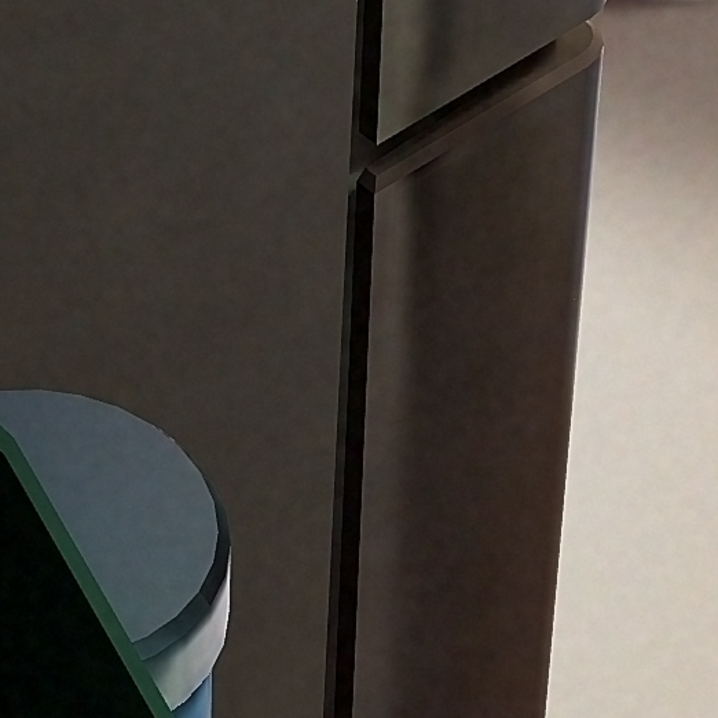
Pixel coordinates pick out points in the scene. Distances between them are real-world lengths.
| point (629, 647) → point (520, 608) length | 120.5 cm |
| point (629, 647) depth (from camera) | 232.6 cm |
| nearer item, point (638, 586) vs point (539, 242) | Point (539, 242) |
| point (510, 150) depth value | 101.1 cm |
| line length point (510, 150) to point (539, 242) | 3.4 cm |
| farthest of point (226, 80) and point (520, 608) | Point (520, 608) |
